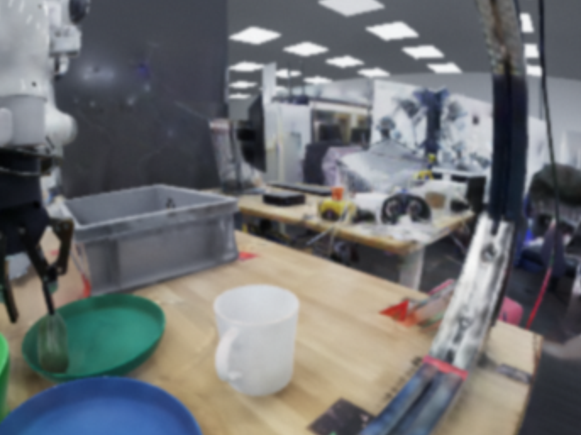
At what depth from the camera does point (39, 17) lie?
20.1cm

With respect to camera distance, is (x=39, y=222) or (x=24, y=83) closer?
(x=24, y=83)

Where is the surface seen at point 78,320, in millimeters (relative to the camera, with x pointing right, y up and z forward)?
(-284, -133, 349)

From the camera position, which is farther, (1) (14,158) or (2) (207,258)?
(2) (207,258)

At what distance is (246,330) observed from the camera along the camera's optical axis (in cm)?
23.0

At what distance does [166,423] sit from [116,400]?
0.060 metres

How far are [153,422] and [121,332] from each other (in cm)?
16.1

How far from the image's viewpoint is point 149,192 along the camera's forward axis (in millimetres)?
815

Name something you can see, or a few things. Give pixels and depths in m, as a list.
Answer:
- white mug [260, 339]: 0.233 m
- gray storage bin [141, 242]: 0.457 m

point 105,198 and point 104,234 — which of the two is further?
point 105,198

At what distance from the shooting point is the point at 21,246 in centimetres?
24.0

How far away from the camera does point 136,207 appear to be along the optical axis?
2.593 ft

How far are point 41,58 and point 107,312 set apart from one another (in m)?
0.333

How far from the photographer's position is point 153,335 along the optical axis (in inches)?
13.14

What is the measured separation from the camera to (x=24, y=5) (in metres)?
0.181

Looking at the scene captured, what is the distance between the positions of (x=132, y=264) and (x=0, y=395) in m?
0.308

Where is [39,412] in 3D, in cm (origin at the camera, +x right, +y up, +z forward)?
(-21.9, -16.6, 18.2)

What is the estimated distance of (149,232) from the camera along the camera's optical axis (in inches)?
18.39
